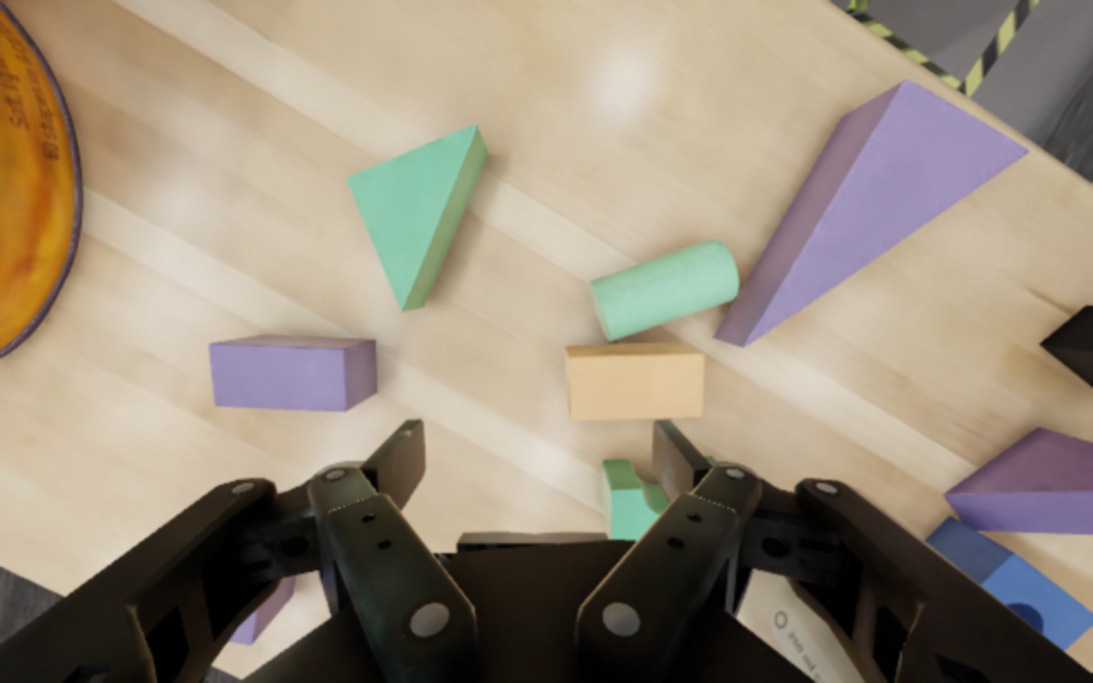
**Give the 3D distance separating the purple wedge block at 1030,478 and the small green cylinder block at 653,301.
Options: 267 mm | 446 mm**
267 mm

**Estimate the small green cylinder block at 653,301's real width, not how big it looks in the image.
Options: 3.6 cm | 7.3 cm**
3.6 cm

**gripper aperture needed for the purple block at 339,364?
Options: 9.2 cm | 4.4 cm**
4.4 cm

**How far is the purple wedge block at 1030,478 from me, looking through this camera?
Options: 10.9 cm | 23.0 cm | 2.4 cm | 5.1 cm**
23.0 cm

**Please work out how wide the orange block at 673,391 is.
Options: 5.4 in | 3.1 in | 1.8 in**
1.8 in

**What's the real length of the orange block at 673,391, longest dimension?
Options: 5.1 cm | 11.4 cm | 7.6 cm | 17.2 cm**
7.6 cm

